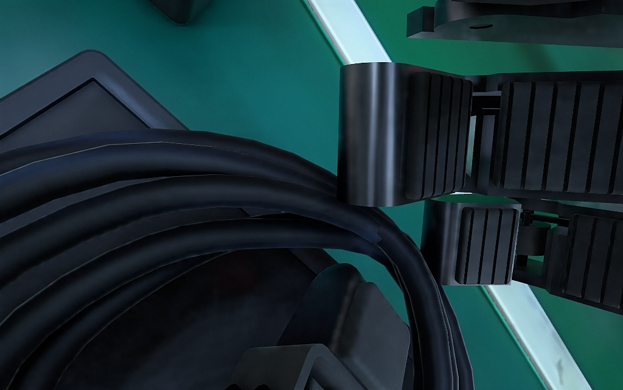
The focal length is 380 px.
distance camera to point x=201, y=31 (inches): 10.0
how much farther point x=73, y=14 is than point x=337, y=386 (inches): 6.0
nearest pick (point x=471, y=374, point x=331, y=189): point x=331, y=189
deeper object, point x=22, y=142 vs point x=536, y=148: point x=22, y=142
